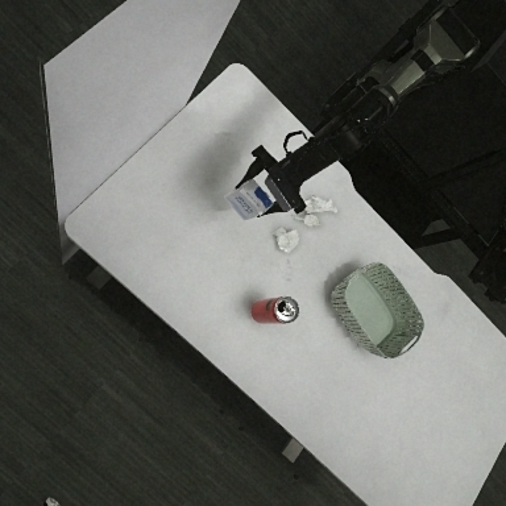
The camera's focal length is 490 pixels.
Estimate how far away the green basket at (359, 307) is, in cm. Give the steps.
Real size ≈ 17.0 cm
Edges: (349, 333), (408, 293)
Size in pixels = √((408 − 349)² + (333 − 293)²) = 71 px
Depth = focal length × real size / size in pixels = 490 × 17.0 / 71 = 117.3 cm
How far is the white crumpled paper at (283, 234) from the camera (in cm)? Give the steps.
Real size ≈ 6.2 cm
Edges: (277, 228), (295, 246)
Size in pixels = √((295 − 277)² + (246 − 228)²) = 25 px
Depth = focal length × real size / size in pixels = 490 × 6.2 / 25 = 121.5 cm
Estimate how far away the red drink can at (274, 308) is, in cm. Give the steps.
Real size ≈ 5.4 cm
Edges: (274, 297), (274, 323)
Size in pixels = 323 − 297 = 26 px
Depth = focal length × real size / size in pixels = 490 × 5.4 / 26 = 101.8 cm
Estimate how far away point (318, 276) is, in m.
1.187
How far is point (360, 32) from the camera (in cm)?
228.6
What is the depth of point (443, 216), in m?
1.380
